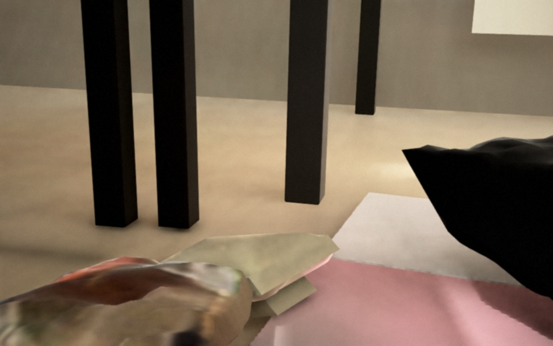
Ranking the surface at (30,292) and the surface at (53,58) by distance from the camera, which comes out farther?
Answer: The surface at (53,58).
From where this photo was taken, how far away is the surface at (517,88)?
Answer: 103.4 cm.
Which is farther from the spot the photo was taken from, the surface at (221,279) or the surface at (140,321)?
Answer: The surface at (221,279).
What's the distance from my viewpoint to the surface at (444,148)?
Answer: 35.4 cm.
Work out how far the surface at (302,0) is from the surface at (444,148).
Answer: 19.6 cm.
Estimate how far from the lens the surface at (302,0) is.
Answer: 49.1 cm.
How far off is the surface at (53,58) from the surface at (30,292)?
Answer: 102.7 cm.
